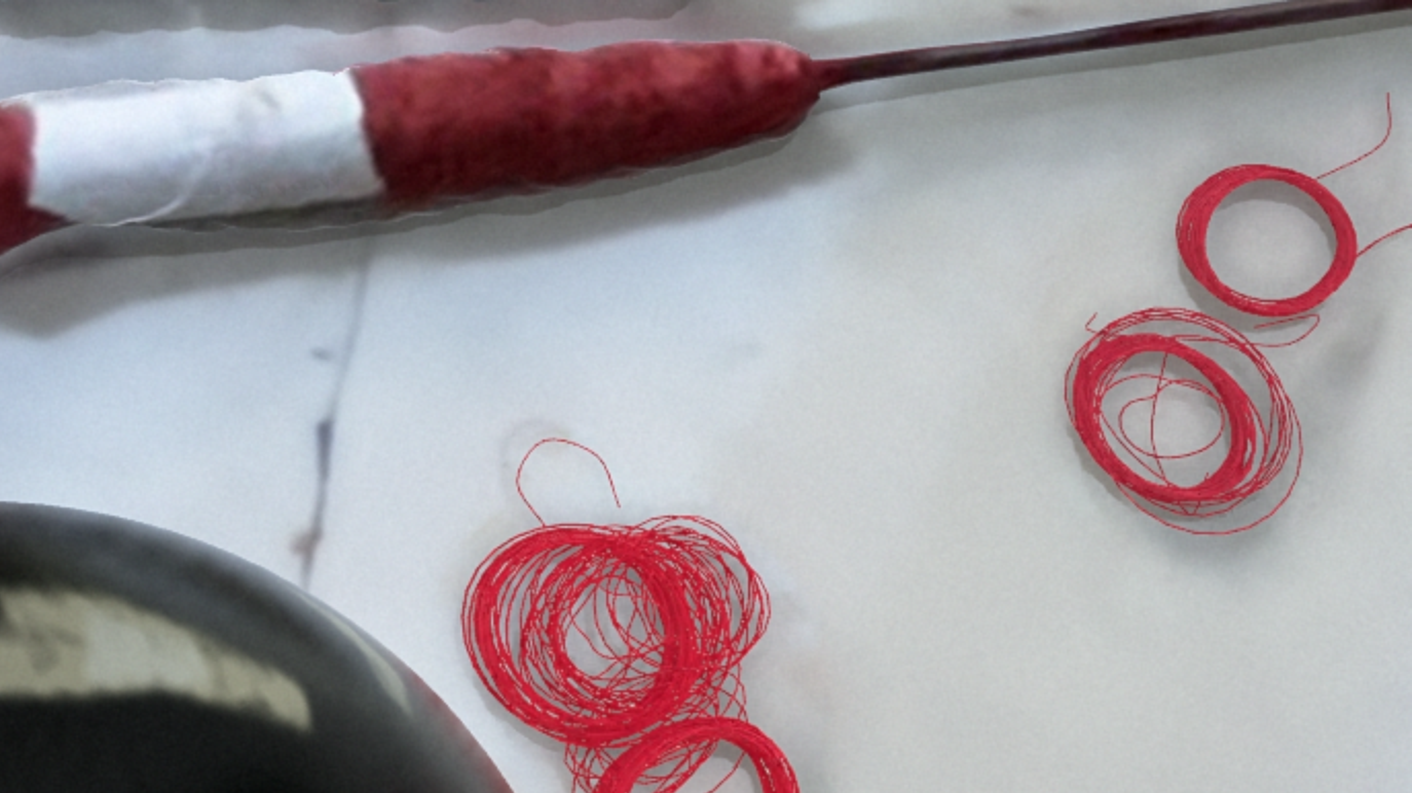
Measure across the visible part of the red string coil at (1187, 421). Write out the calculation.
Real size ~ 4.7 cm
Edges: (1085, 447), (1286, 396)
Size in pixels = sqrt((1286 - 1085)**2 + (447 - 396)**2) = 207 px
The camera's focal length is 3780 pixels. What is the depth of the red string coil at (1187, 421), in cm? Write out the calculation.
Distance = focal length * real size / size in pixels = 3780 * 4.7 / 207 = 85.8 cm
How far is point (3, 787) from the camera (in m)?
0.619
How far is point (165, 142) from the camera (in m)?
0.854
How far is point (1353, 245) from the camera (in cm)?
86.2
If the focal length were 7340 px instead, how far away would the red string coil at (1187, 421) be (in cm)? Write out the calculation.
Distance = focal length * real size / size in pixels = 7340 * 4.7 / 207 = 166.7 cm
